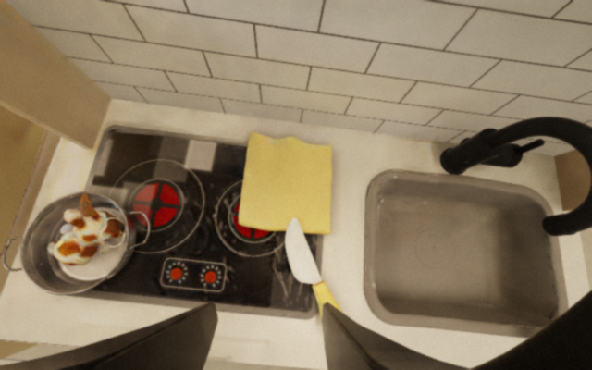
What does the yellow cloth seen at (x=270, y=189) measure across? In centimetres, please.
The yellow cloth seen at (x=270, y=189): about 10.5 centimetres.
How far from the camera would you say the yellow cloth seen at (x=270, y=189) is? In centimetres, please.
Around 30.2 centimetres.
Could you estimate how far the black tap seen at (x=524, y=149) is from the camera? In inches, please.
Somewhere near 11.2 inches.
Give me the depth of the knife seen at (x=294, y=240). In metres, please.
Close to 0.288 metres.
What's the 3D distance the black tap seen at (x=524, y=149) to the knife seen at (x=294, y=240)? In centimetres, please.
Looks like 27.2 centimetres.
